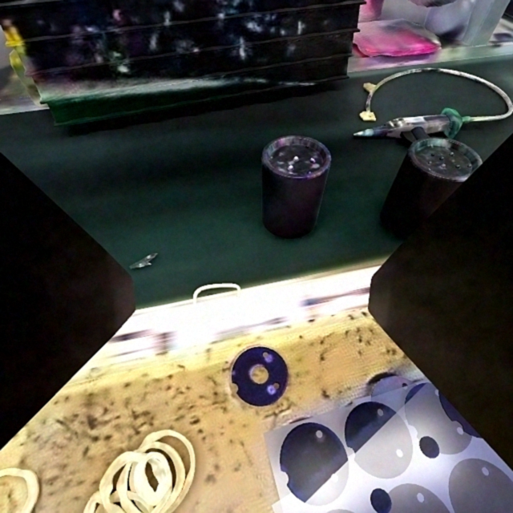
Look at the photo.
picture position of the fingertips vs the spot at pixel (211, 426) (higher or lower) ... higher
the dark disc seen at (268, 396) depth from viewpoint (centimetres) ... 24.2
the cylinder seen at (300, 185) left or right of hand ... right
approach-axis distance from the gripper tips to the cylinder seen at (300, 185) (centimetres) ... 21.9
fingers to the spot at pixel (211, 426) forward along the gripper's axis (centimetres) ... 10.0
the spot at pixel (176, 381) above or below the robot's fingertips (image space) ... below
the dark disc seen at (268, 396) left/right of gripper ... right
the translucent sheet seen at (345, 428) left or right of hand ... right
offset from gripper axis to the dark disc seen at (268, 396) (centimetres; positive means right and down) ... [1.2, 13.8]
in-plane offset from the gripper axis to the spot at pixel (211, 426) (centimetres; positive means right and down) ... [-3.4, 15.3]
